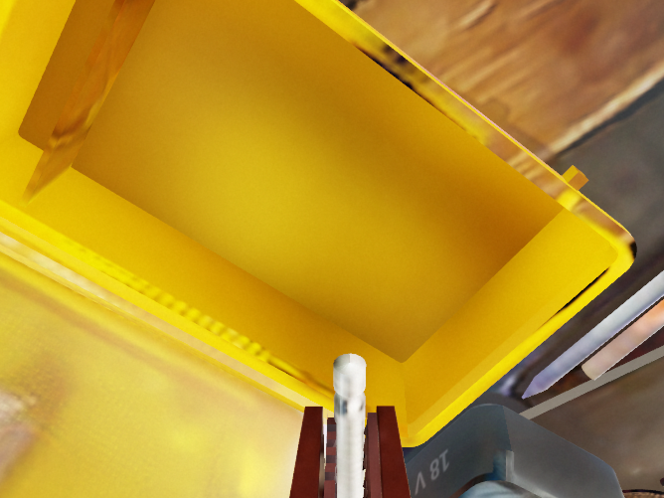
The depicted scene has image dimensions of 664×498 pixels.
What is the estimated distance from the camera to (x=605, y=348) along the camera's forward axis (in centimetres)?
22.3

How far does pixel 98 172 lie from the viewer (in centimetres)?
19.6

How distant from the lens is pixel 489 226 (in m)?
0.198

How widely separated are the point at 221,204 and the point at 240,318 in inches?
1.58

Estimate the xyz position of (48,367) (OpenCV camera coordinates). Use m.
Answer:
(-0.085, 0.035, 0.173)

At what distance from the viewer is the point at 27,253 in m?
0.169

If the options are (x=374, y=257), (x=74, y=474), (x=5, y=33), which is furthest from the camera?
(x=374, y=257)

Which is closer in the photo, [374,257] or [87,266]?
[87,266]

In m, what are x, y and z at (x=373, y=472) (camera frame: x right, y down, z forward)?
(0.008, 0.043, 0.109)

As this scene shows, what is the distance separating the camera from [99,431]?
17.6 centimetres

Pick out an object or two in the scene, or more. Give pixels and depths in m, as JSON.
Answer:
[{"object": "grey pencil", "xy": [576, 356], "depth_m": 0.221}]

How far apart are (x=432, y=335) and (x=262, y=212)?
3.24 inches

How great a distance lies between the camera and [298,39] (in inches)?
6.73

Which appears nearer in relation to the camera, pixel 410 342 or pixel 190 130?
pixel 190 130

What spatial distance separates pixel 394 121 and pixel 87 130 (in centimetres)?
9.9

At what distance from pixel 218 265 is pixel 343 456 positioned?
10.1 centimetres

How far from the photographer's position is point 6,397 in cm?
16.8

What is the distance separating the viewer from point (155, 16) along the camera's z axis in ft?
0.558
